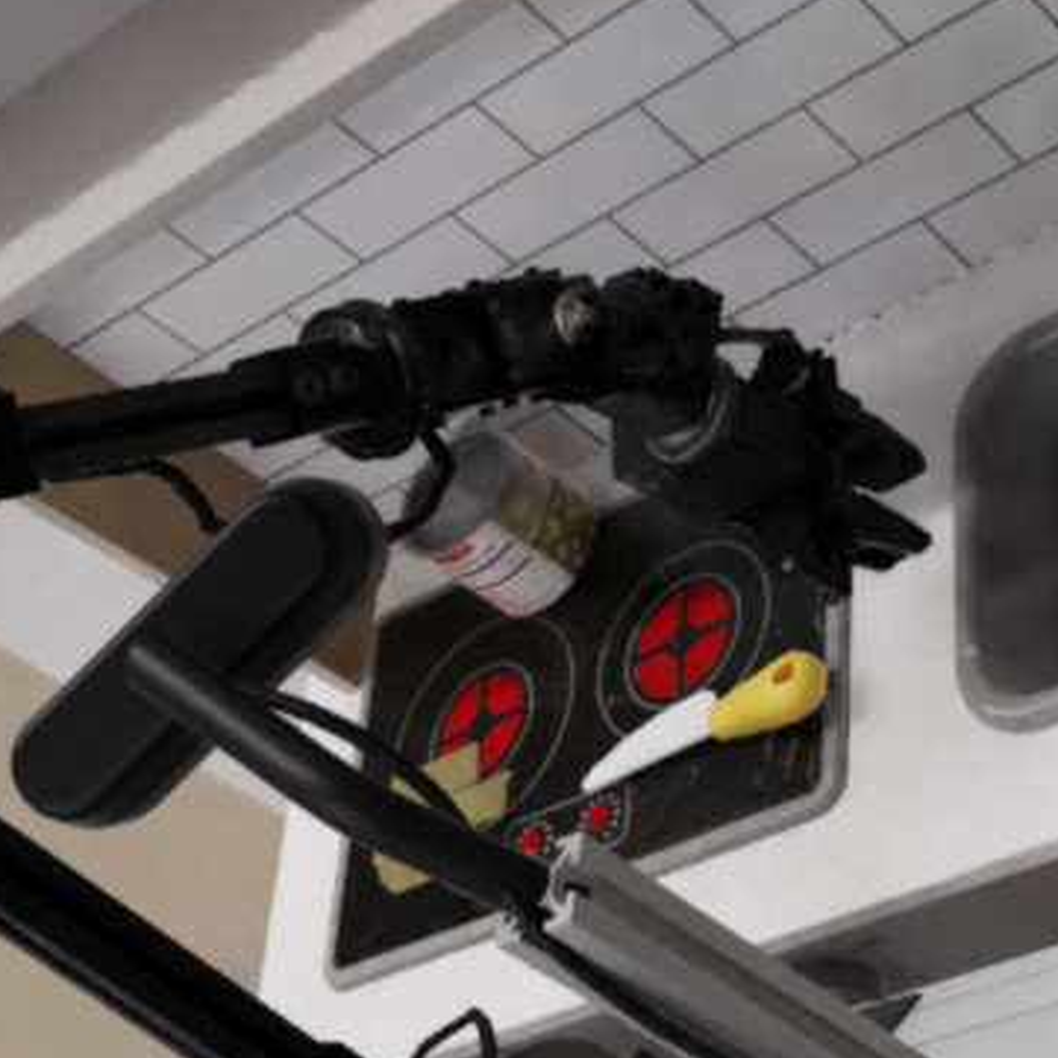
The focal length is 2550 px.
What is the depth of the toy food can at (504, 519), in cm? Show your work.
Actual size: about 6.3 cm
Endpoints: (464, 587), (540, 460)
Size in pixels = sqrt((540 - 464)^2 + (587 - 460)^2) = 148 px
Depth = focal length * actual size / size in pixels = 2550 * 6.3 / 148 = 108.5 cm
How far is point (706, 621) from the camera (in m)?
1.02
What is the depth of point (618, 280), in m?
0.84
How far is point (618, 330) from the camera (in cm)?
80.2
